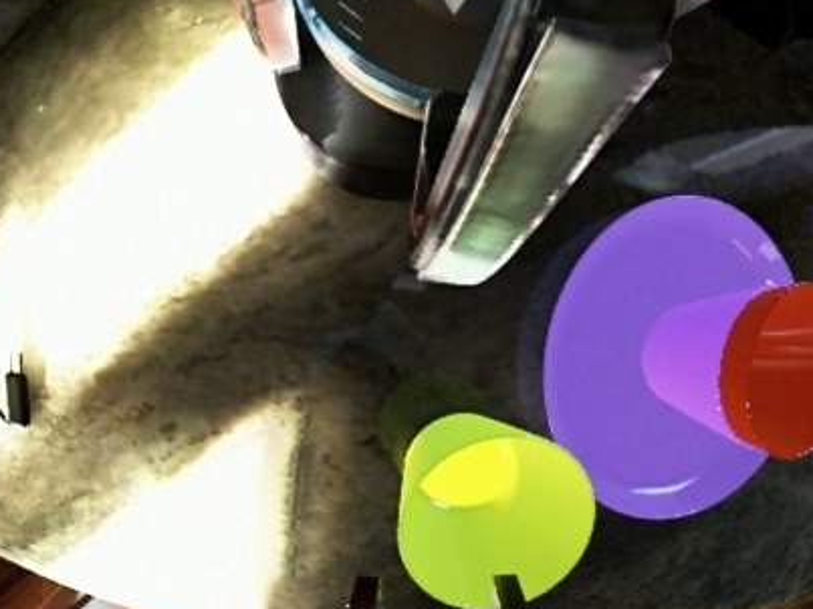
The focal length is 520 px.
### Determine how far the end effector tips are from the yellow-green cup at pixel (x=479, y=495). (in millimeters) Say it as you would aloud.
One hundred thirty-three millimetres

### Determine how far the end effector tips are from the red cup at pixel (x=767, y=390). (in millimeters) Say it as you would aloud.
Two hundred three millimetres

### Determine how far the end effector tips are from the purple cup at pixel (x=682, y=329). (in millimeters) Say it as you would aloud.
One hundred seventy-one millimetres

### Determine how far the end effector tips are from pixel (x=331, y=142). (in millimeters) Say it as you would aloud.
One hundred ninety-four millimetres

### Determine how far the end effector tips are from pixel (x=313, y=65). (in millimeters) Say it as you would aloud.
Two hundred thirty millimetres

